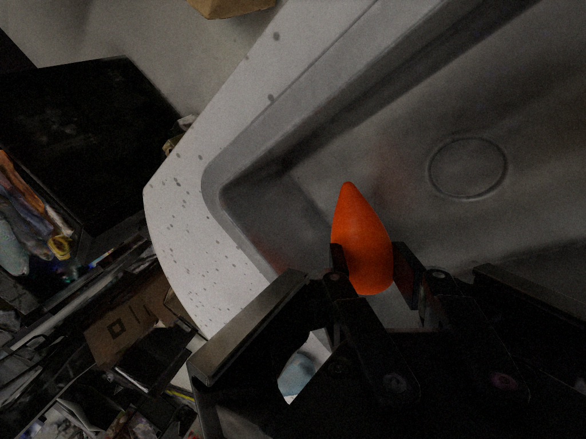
What is the direct line distance between the spot at pixel x=103, y=37 and the orange toy carrot @ x=365, y=263?
1.128 metres
What depth would a depth sensor at the camera report for the spot at pixel x=580, y=49?
0.118 metres
Estimate the distance from the camera to the orange toy carrot @ x=365, y=263.
0.154 metres
the depth at the spot at pixel x=205, y=195?
0.175 metres
Camera-to-spot at pixel x=158, y=47 range?
0.804 metres
